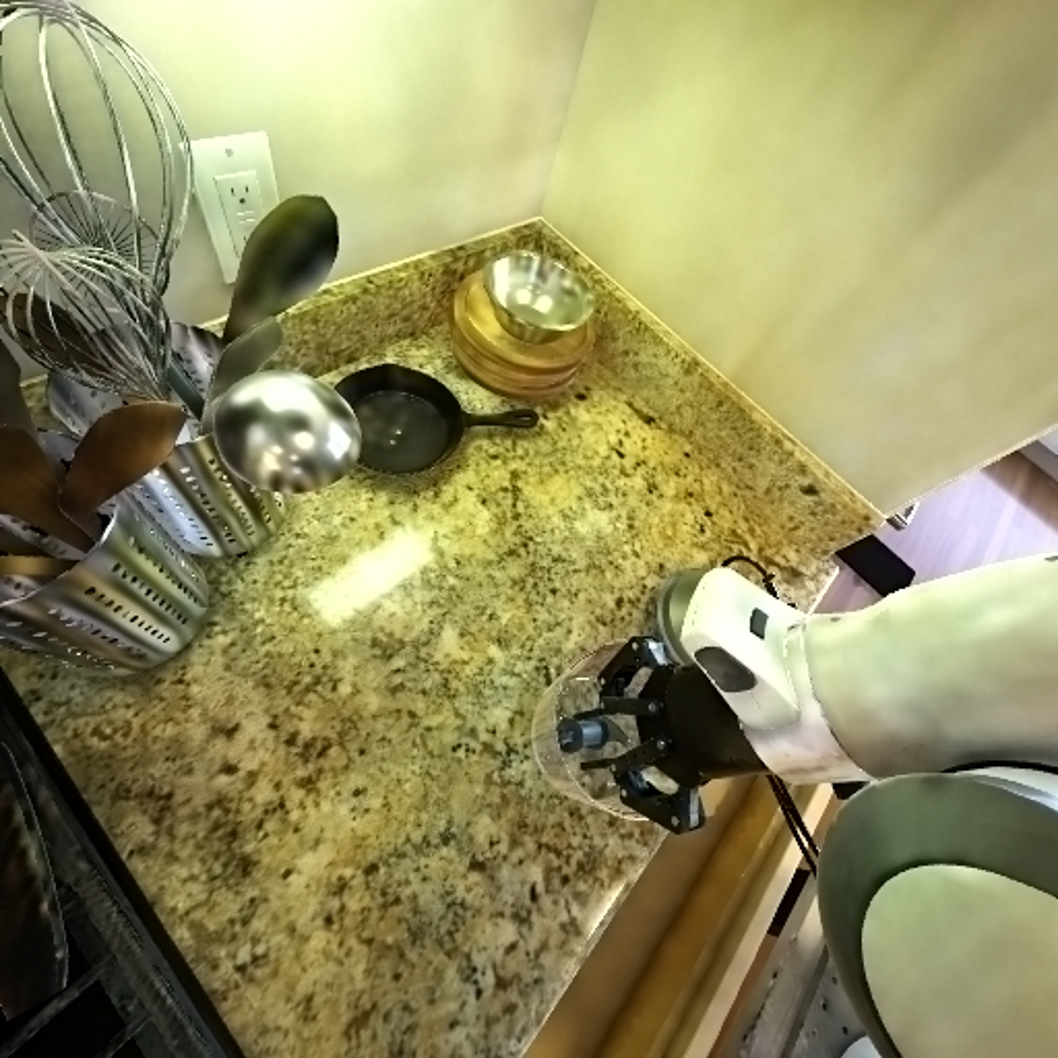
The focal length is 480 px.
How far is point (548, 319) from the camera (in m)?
0.635
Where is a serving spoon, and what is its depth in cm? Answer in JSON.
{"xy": [288, 242], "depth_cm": 31.9}
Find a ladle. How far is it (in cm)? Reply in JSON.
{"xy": [275, 422], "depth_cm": 27.7}
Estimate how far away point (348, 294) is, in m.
0.533
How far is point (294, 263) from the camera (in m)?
0.329
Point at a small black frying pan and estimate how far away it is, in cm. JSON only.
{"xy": [420, 412], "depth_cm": 60.2}
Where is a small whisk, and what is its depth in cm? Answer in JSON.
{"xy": [77, 251], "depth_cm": 24.4}
